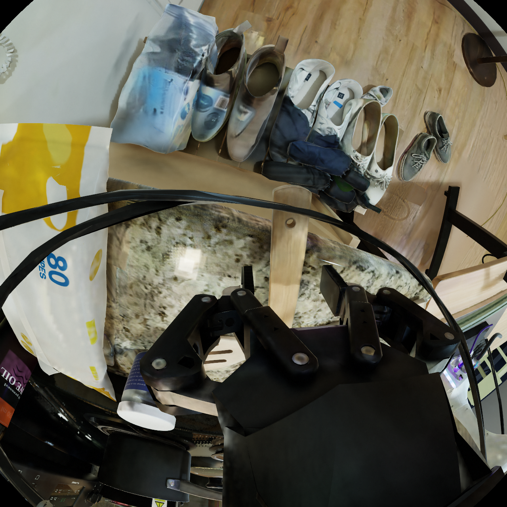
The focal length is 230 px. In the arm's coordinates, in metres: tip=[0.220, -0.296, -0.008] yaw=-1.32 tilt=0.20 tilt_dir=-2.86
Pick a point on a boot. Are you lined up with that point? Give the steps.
Boot: pixel (217, 82)
Where the gripper would land: (285, 273)
Offset right in the picture: about -0.074 m
Offset up in the picture: about 0.186 m
Picture right, in the arm's axes = (cos(yaw), sin(yaw)) = (cos(-1.32), sin(-1.32)) = (0.248, -0.969)
Picture up, in the arm's axes = (-sin(yaw), cos(yaw)) = (0.969, 0.248)
Move = offset right * picture right + offset up * picture up = -0.074 * (0.248, -0.969) + 0.186 * (0.969, 0.248) = (0.162, 0.118) m
Goal = tip + move = (0.220, -0.296) + (0.162, 0.118) = (0.382, -0.178) m
Distance to move = sqrt(0.162^2 + 0.118^2) = 0.200 m
Lined up (within 0.02 m)? 0.200 >= 0.02, so no
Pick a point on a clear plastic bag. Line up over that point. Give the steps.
Clear plastic bag: pixel (167, 127)
Where the gripper would land: (285, 273)
Offset right in the picture: about -0.157 m
Offset up in the picture: about 0.112 m
Picture right, in the arm's axes = (cos(yaw), sin(yaw)) = (cos(-1.32), sin(-1.32)) = (0.248, -0.969)
Picture up, in the arm's axes = (-sin(yaw), cos(yaw)) = (0.969, 0.248)
Move = offset right * picture right + offset up * picture up = -0.157 * (0.248, -0.969) + 0.112 * (0.969, 0.248) = (0.070, 0.180) m
Goal = tip + move = (0.220, -0.296) + (0.070, 0.180) = (0.290, -0.116) m
Distance to move = sqrt(0.070^2 + 0.180^2) = 0.193 m
Lined up before the move (within 0.02 m)? 0.193 >= 0.02, so no
